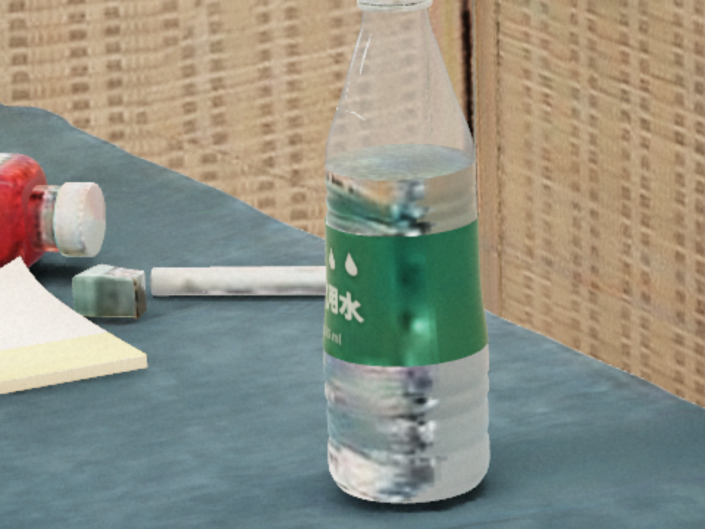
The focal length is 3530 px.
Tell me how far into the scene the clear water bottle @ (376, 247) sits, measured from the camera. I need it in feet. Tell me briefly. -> Maybe 4.7 feet.
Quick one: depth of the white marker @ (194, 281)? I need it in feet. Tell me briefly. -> About 5.8 feet from the camera.
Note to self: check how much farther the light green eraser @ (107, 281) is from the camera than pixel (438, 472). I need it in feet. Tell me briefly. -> I'd say 1.0 feet.
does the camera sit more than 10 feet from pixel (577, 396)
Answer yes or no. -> No.
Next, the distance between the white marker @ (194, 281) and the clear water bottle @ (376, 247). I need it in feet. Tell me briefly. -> Close to 1.2 feet.
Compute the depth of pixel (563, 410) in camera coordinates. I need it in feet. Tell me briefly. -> I'd say 5.2 feet.
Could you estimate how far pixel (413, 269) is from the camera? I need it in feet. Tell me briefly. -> 4.7 feet from the camera.
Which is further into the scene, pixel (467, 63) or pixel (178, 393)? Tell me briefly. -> It would be pixel (467, 63).
